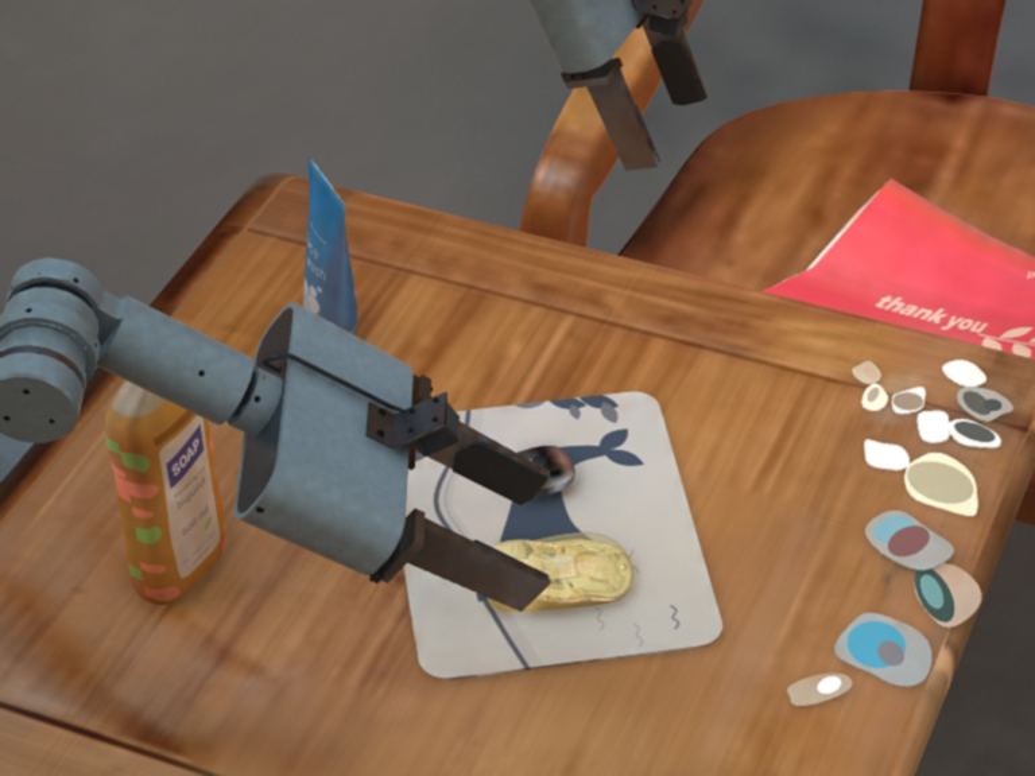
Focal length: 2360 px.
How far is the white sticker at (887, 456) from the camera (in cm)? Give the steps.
Actual size ~ 3.3 cm
Edges: (865, 452), (909, 461)
Apparent size = sqrt((909 - 865)**2 + (461 - 452)**2) = 45 px
Depth = focal length * actual size / apparent size = 2360 * 3.3 / 45 = 173.1 cm
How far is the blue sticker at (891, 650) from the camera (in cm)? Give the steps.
Actual size ~ 6.4 cm
Edges: (846, 629), (929, 669)
Apparent size = sqrt((929 - 846)**2 + (669 - 629)**2) = 92 px
Depth = focal length * actual size / apparent size = 2360 * 6.4 / 92 = 164.2 cm
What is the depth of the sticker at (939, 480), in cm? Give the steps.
Actual size ~ 5.5 cm
Edges: (905, 469), (976, 493)
Apparent size = sqrt((976 - 905)**2 + (493 - 469)**2) = 75 px
Depth = focal length * actual size / apparent size = 2360 * 5.5 / 75 = 173.1 cm
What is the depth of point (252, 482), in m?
1.289
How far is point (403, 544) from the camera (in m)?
1.312
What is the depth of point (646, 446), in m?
1.771
